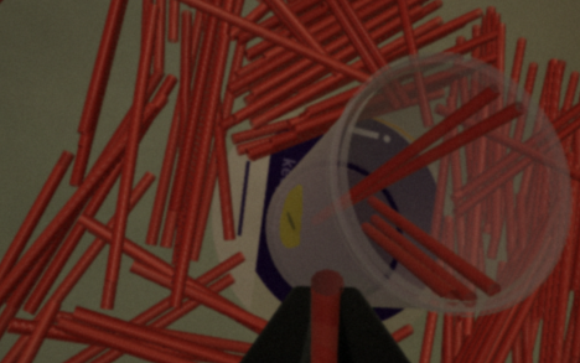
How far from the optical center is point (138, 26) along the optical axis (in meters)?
0.34

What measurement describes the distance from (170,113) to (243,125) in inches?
1.45

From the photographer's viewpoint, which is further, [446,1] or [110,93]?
[446,1]

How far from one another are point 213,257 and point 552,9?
0.27 metres

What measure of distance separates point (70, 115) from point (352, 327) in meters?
0.26

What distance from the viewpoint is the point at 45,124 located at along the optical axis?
1.046 feet

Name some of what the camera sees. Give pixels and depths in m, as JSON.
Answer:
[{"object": "red straw", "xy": [47, 188], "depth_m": 0.302}]

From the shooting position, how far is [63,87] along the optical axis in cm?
32.5

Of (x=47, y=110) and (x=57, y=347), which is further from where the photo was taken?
(x=47, y=110)

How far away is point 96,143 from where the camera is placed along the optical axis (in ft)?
1.06

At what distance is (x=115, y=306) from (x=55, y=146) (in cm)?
7.9

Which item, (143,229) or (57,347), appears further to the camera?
(143,229)

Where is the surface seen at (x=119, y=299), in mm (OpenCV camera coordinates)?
(-77, 53, 311)

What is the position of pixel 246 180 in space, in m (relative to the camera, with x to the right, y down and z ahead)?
(-0.022, -0.001, 0.339)

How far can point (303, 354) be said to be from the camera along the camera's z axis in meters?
0.09

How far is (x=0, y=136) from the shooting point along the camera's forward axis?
31.2 cm

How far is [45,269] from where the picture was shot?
0.31m

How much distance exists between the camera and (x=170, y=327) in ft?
1.03
